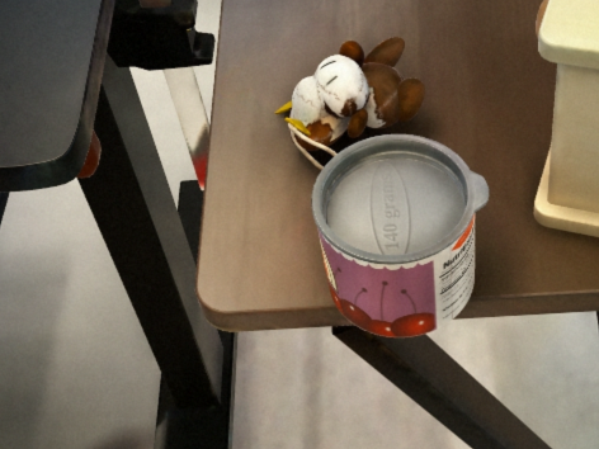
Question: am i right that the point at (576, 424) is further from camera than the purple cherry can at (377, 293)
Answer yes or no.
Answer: Yes

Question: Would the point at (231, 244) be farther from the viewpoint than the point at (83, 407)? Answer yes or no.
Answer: No

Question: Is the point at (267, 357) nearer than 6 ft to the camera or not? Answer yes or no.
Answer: Yes

